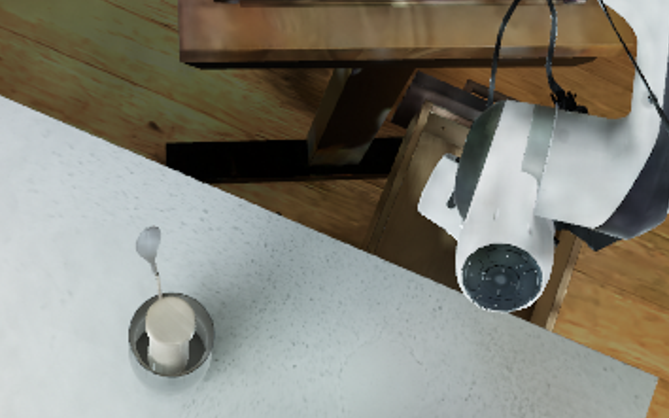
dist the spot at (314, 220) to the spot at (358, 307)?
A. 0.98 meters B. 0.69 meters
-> A
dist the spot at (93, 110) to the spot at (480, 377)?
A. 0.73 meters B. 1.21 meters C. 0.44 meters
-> B
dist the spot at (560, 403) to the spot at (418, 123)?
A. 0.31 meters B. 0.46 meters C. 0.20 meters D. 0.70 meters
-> B
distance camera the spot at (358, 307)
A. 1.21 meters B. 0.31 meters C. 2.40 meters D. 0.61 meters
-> A
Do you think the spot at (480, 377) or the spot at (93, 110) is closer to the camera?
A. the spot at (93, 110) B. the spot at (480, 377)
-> B
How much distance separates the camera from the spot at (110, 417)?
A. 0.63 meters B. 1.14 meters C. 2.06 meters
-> B
